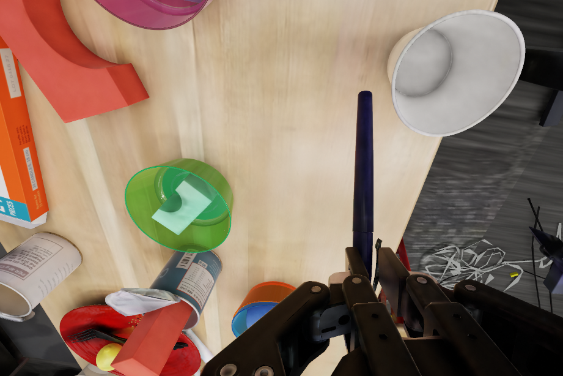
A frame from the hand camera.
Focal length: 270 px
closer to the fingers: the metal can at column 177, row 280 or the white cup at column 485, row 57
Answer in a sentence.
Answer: The white cup is nearer.
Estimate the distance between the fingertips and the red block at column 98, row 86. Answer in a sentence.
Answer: The gap is 28.0 centimeters.
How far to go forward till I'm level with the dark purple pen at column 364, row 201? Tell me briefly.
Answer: 0.5 centimeters in the pointing direction.
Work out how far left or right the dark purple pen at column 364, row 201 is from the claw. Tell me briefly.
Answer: Just about 0.2 centimeters left.
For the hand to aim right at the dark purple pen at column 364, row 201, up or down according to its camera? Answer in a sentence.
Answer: The gripper should go up.
